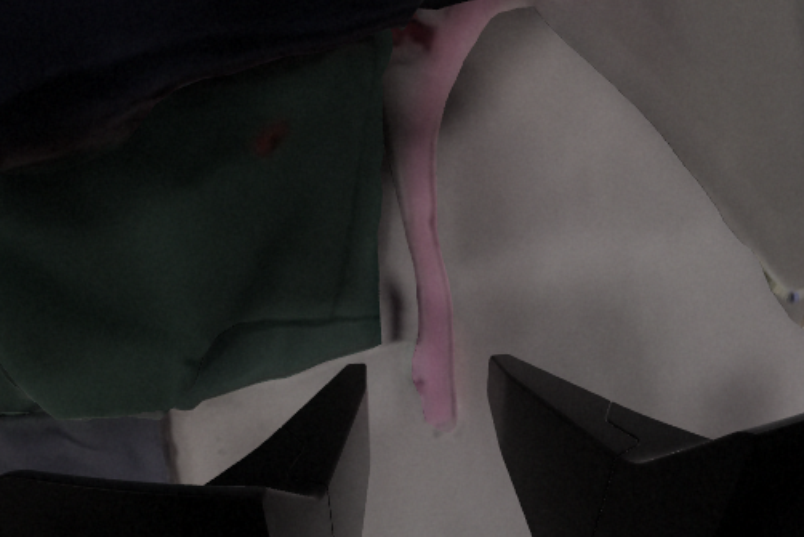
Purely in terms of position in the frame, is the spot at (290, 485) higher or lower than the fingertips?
In the frame, the spot at (290, 485) appears lower than the fingertips.

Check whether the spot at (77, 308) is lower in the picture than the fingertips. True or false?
False.

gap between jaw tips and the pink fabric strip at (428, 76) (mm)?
Something like 81 mm.

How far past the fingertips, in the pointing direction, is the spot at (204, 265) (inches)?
0.5 in or so.

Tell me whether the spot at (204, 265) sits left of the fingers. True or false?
True.

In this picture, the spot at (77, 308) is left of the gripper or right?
The spot at (77, 308)? left.

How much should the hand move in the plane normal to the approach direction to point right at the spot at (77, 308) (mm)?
It's 83 mm to the left and 14 mm up in the gripper's frame.

